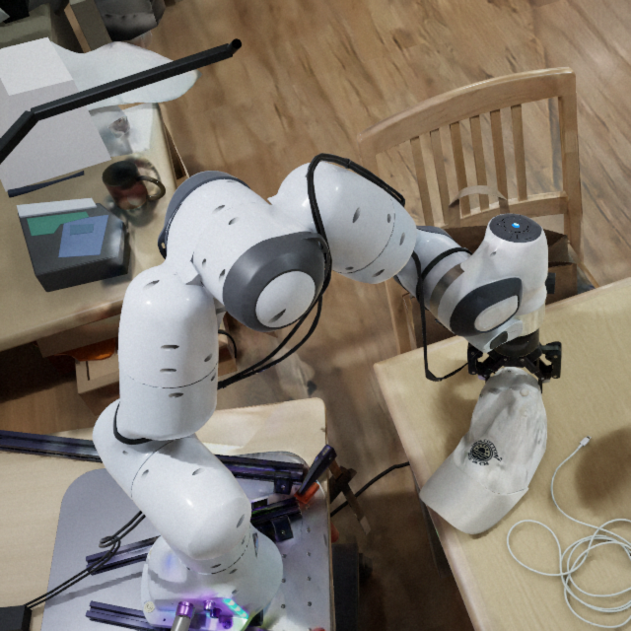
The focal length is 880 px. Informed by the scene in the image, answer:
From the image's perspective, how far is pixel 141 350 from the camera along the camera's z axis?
2.995 ft

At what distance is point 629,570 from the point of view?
125.6 centimetres

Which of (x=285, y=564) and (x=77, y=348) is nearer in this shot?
(x=285, y=564)

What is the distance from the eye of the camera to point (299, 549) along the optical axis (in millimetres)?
1404

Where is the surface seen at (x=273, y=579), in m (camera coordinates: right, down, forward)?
(-0.063, 0.395, 1.314)

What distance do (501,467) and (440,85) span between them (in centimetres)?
214.0

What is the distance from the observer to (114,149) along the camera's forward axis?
2567 mm

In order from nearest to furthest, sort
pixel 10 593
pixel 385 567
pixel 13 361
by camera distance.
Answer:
pixel 10 593 < pixel 385 567 < pixel 13 361

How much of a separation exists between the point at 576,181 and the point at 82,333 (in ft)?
4.538

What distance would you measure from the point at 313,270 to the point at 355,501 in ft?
2.731

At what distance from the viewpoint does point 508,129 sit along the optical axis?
116.58 inches

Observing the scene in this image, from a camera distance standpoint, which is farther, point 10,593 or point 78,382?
point 78,382

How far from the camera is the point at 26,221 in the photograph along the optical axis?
92.17 inches

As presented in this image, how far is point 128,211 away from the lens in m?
2.394

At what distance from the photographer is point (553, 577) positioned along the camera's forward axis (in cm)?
127.0

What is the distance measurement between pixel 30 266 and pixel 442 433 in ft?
4.445

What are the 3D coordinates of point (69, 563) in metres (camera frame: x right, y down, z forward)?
(-0.411, 0.414, 1.466)
